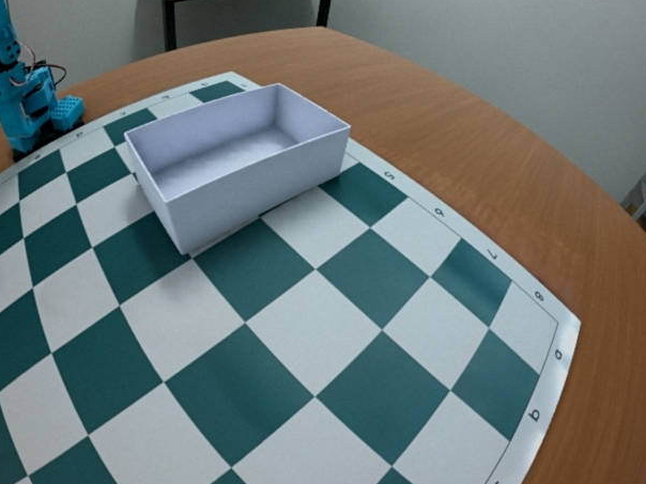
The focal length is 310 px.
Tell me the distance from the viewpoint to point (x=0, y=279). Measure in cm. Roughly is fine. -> 14
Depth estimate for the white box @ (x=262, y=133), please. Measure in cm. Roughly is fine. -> 28
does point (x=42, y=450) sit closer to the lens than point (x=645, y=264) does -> yes
